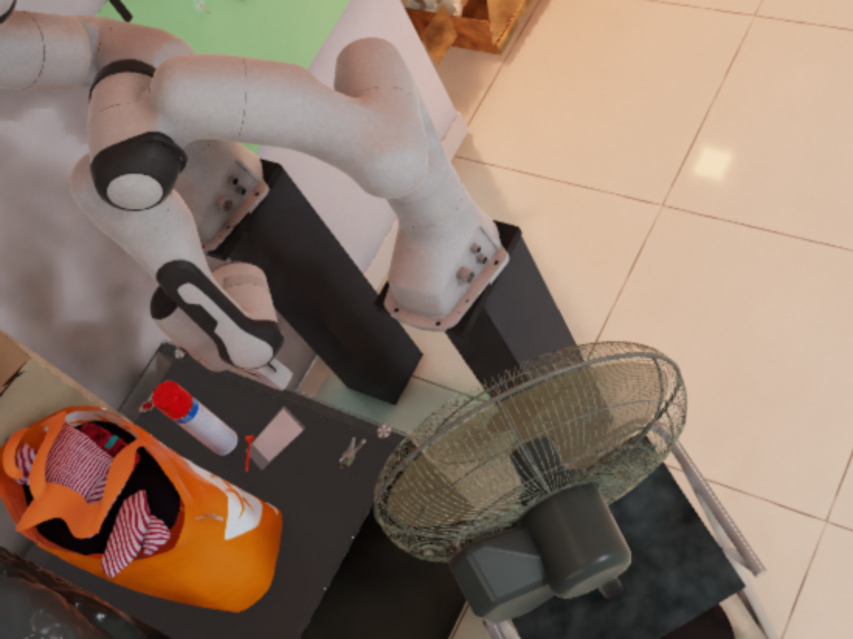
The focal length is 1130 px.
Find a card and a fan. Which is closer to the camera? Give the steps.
Card: at (283, 422), depth ~ 200.6 cm
Fan: at (590, 404), depth ~ 161.7 cm
Comparison: 161.7 < 200.6
Answer: fan
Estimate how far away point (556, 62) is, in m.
3.010
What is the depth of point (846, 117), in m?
2.651
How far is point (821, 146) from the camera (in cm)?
263.2
